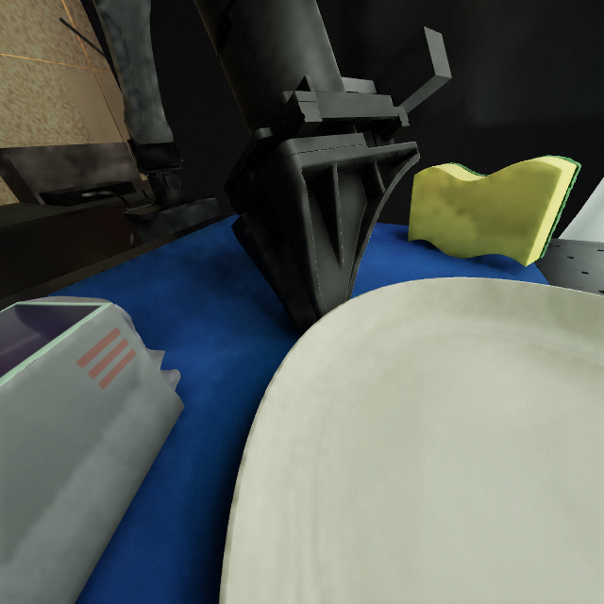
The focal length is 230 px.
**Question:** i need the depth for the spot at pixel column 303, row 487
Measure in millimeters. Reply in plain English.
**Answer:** 73 mm, roughly.

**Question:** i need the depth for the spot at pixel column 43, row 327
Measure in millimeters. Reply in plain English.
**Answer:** 62 mm, roughly.

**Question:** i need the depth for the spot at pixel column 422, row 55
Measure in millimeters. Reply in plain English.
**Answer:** 133 mm, roughly.

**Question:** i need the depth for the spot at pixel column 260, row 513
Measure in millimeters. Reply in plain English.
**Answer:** 60 mm, roughly.

